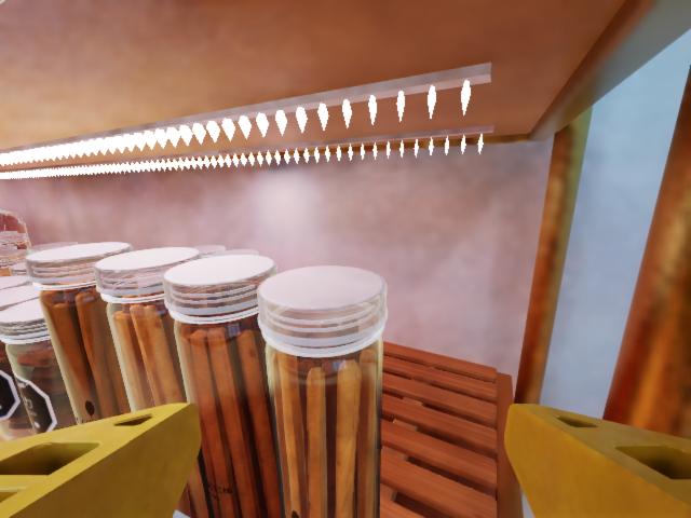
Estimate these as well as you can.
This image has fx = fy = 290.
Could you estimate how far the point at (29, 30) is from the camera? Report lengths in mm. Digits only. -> 93
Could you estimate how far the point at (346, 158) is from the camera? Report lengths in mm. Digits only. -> 442
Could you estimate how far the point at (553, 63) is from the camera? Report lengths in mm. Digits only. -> 125
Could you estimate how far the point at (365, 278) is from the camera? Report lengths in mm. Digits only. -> 129
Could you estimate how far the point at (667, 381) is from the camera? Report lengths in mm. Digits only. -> 87
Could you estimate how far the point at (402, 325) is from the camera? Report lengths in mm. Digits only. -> 466
